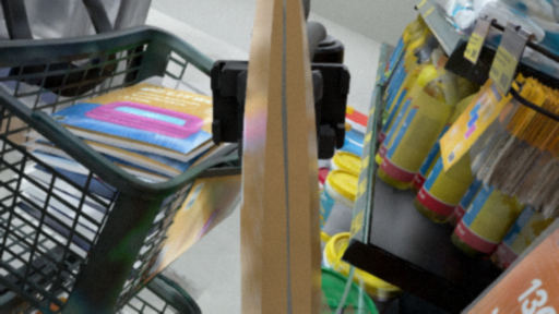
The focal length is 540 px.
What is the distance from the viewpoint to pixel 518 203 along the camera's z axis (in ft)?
3.064

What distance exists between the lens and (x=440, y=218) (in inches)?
41.75

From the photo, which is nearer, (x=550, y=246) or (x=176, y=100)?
(x=550, y=246)

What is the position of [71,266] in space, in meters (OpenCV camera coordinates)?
(-0.323, 0.171, 0.832)

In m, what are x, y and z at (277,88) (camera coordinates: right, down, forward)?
(0.000, -0.011, 0.085)

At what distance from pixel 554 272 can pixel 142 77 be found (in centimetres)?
87.8

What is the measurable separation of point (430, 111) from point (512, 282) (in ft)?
2.321

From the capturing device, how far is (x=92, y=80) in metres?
0.907

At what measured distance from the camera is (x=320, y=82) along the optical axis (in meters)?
0.366

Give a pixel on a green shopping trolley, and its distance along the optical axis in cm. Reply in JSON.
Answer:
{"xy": [126, 241], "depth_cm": 66.7}

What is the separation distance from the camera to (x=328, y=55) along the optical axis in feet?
1.537

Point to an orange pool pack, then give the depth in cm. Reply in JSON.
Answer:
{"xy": [288, 147], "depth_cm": 8.9}

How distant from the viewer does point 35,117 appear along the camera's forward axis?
2.013 feet

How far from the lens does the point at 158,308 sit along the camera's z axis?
5.772 feet

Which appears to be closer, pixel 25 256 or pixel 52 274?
pixel 52 274

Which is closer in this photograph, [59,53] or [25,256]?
[59,53]

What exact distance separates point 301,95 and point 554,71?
0.797 metres

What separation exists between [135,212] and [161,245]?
0.572 ft

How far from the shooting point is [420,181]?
1.139m
